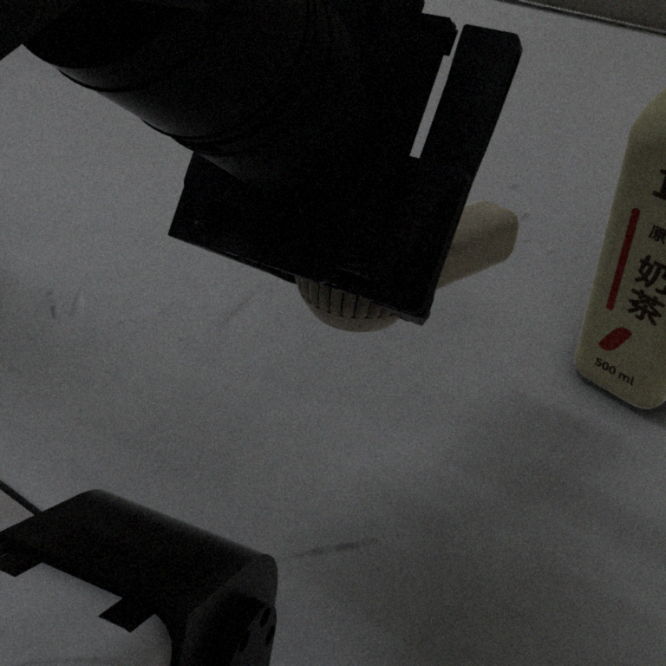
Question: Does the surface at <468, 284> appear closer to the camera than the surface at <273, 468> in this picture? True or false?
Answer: false

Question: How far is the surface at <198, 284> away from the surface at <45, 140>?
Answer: 26.2 cm

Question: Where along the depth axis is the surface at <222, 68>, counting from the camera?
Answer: 17.6 cm

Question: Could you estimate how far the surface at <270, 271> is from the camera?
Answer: 33.5 cm

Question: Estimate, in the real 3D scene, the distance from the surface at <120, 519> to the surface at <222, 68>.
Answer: 15.0 cm

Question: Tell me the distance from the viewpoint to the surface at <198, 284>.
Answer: 55.4 cm

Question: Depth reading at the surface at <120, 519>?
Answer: 25.4 cm

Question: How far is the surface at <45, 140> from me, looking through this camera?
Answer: 70.3 cm

